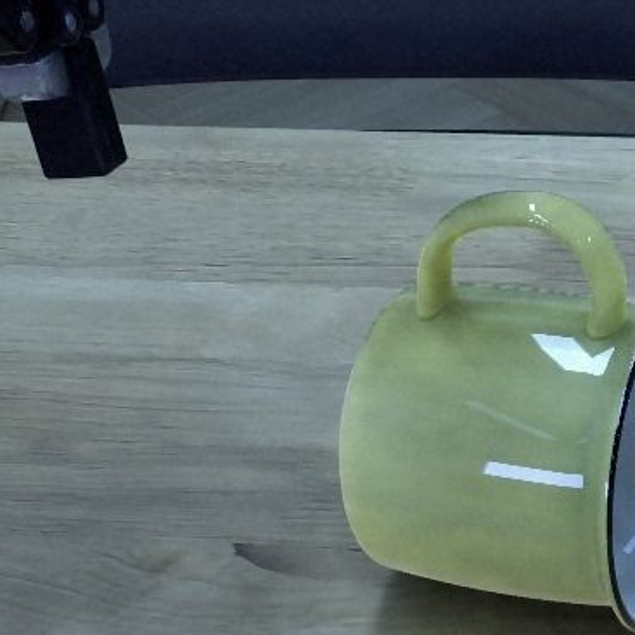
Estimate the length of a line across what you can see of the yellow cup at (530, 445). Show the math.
Real span ~ 11.0 cm
Edge pixels: (492, 591), (591, 213)
Span in pixels = sqrt((591 - 492)**2 + (591 - 213)**2) = 391 px
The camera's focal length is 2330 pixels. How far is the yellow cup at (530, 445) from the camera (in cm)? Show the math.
Distance = focal length * real span / span in pixels = 2330 * 11.0 / 391 = 65.5 cm
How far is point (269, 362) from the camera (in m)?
0.791
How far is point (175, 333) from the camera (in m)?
0.808
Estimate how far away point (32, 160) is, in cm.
91.7
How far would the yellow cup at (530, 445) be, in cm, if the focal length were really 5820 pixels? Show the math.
Distance = focal length * real span / span in pixels = 5820 * 11.0 / 391 = 163.7 cm
